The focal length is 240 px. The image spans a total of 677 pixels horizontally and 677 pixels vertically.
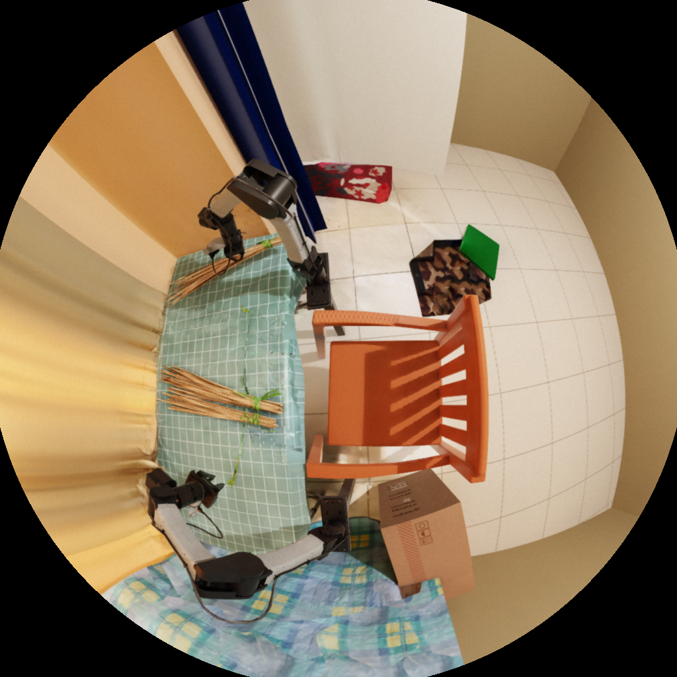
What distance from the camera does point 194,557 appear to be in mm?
238

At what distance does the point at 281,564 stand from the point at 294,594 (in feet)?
1.772

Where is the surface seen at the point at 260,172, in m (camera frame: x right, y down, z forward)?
(-0.171, -0.362, 0.420)

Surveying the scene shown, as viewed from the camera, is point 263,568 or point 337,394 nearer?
point 263,568

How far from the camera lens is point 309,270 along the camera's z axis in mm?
714

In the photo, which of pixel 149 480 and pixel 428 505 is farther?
pixel 428 505

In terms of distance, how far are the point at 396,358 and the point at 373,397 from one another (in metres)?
0.168

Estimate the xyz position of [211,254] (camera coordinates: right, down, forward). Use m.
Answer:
(-0.430, -0.285, 0.703)

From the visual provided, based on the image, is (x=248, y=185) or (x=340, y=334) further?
(x=340, y=334)

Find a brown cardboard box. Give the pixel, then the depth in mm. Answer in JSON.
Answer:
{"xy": [446, 589], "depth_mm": 522}

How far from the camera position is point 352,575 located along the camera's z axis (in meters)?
0.668

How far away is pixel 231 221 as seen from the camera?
613 millimetres

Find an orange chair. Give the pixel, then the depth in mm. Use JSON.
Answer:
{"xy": [372, 389], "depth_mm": 859}

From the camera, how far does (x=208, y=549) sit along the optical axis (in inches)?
25.43

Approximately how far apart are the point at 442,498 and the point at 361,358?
0.646m

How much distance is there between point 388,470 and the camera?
2.066 ft

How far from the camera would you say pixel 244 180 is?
15.10 inches

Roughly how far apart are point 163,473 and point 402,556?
0.843m

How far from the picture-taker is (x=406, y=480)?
3.495 feet
